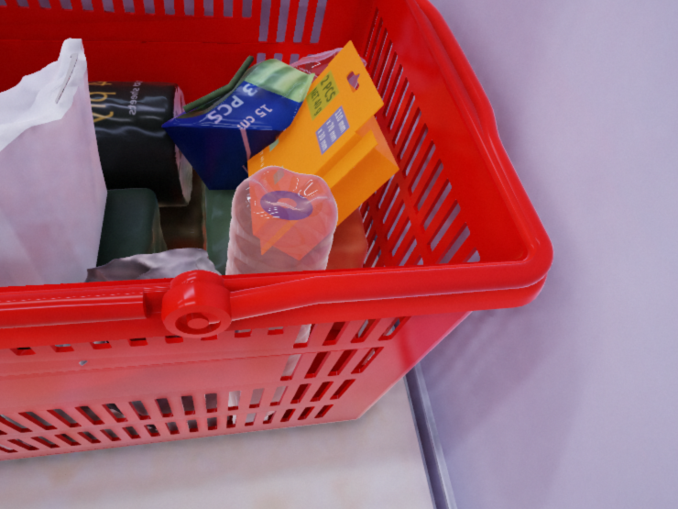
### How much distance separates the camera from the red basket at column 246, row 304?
It's roughly 6.7 inches from the lens.

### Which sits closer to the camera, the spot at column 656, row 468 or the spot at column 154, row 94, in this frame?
The spot at column 656, row 468 is nearer the lens.

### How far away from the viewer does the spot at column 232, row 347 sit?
It's roughly 9.0 inches from the lens.

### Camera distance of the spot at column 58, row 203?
I'd say 9.7 inches.

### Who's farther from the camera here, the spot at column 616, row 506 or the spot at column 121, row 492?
I'd go with the spot at column 121, row 492.

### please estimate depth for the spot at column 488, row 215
I'd estimate 9.1 inches.

